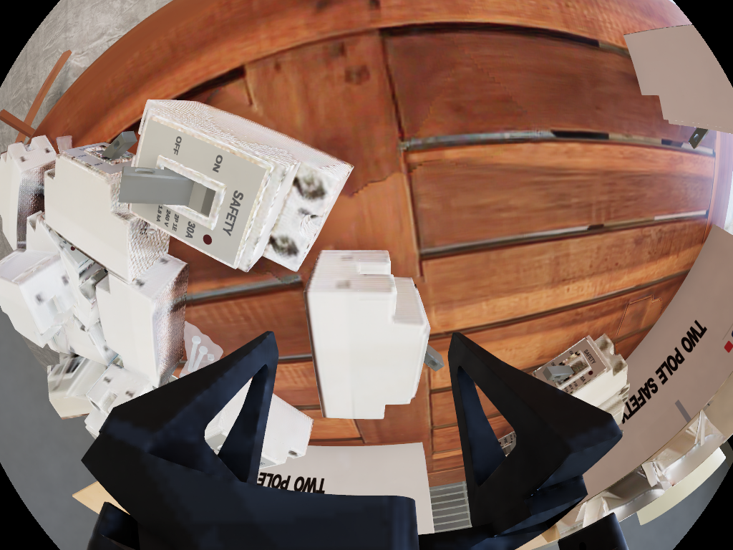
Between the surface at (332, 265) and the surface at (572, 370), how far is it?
approx 16.6cm
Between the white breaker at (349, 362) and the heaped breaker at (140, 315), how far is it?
approx 10.6cm
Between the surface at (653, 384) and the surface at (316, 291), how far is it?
approx 27.0cm
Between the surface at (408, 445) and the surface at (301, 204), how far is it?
approx 21.6cm
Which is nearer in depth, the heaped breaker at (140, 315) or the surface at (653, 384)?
Going with the heaped breaker at (140, 315).
